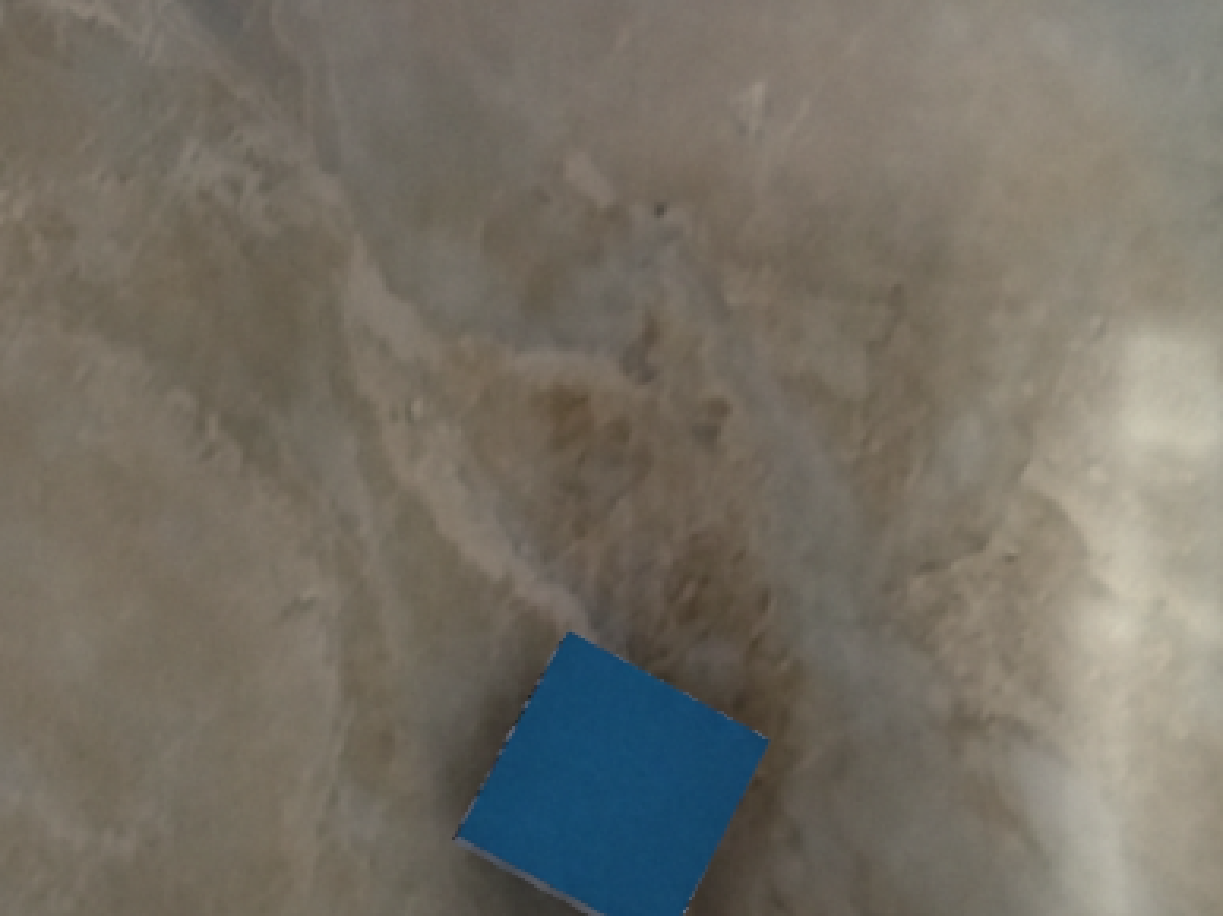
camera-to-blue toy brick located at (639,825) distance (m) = 0.231
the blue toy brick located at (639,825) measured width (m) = 0.032
